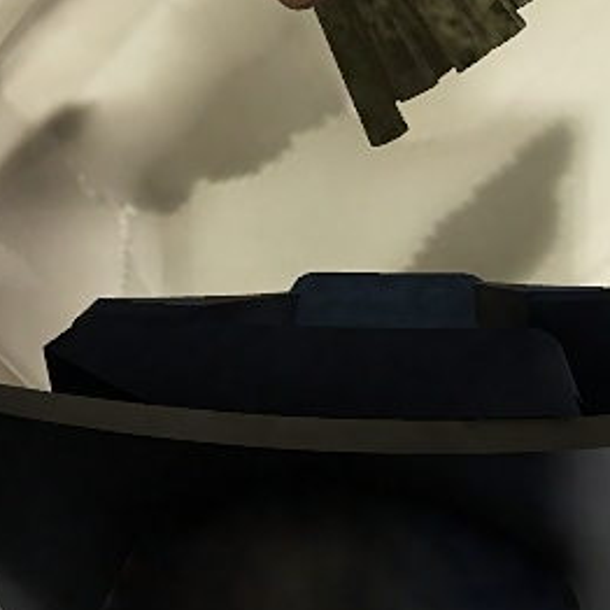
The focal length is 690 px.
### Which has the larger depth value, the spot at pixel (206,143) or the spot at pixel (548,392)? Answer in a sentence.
Of the two, the spot at pixel (206,143) and the spot at pixel (548,392), the farther is the spot at pixel (206,143).

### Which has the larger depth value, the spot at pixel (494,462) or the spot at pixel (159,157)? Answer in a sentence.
Of the two, the spot at pixel (494,462) and the spot at pixel (159,157), the farther is the spot at pixel (159,157).

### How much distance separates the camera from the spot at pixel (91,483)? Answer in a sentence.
The distance from the camera to the spot at pixel (91,483) is 7.6 centimetres.

